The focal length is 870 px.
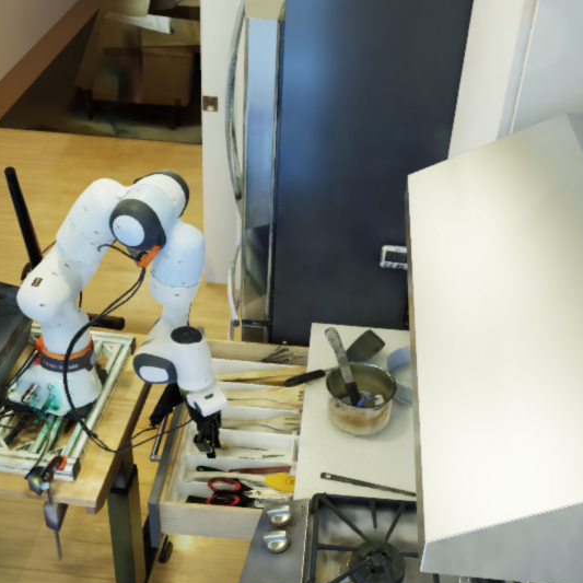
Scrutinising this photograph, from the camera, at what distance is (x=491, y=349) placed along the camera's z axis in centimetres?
98.6

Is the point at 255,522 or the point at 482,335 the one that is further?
the point at 255,522

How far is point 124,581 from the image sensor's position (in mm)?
2490

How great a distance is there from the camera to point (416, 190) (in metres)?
1.37

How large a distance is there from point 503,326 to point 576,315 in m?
0.09

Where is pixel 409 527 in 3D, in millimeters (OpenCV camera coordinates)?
(258, 516, 1885)

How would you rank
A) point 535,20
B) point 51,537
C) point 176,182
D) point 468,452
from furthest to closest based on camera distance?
point 51,537, point 176,182, point 535,20, point 468,452

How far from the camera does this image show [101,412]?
2.14 metres

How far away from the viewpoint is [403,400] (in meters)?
2.20

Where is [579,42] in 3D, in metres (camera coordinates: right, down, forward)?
(0.445, -0.385, 1.339)

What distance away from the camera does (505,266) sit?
43.29 inches

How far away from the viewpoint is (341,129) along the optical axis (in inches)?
83.56

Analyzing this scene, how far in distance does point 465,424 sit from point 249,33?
1375 mm

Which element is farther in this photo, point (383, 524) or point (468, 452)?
point (383, 524)

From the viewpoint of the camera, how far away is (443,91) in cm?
204.6

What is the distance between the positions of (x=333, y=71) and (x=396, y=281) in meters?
0.62

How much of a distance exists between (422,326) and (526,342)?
15.2cm
